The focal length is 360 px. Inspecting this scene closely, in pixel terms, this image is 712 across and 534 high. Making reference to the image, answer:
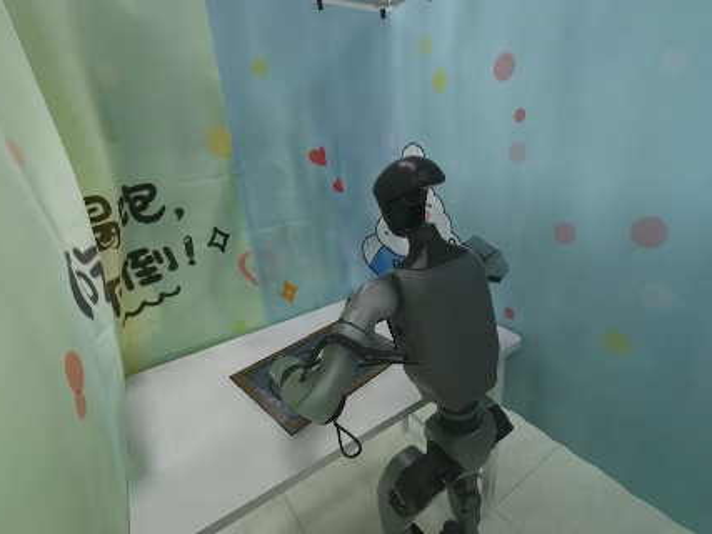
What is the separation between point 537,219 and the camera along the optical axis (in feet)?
2.926

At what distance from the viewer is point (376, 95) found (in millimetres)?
1249

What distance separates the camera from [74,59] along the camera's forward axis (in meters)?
0.810

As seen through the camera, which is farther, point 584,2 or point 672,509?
point 672,509

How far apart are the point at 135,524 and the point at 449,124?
119.5cm

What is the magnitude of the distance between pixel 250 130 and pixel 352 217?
1.415 feet

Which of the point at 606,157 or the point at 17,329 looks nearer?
the point at 17,329

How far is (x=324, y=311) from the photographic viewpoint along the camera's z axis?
4.254 feet

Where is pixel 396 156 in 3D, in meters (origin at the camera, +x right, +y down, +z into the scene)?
(0.155, -0.415, 1.337)

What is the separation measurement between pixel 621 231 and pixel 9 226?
1016mm

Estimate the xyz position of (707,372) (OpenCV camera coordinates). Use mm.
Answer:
(693, 208, 664)

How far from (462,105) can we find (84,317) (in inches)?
39.93

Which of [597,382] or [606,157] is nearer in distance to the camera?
[606,157]

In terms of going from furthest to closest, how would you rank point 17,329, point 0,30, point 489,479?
1. point 489,479
2. point 0,30
3. point 17,329

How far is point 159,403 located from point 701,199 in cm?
123.3

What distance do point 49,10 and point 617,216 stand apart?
4.065ft

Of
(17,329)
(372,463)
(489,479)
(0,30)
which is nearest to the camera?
(17,329)

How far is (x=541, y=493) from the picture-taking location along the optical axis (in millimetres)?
1332

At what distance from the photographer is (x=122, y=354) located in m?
1.006

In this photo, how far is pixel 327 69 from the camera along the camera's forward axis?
113.0 centimetres

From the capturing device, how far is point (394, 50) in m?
1.205

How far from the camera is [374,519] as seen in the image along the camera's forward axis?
1.320 metres

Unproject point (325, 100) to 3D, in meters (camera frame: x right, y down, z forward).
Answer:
(-0.091, -0.529, 1.154)
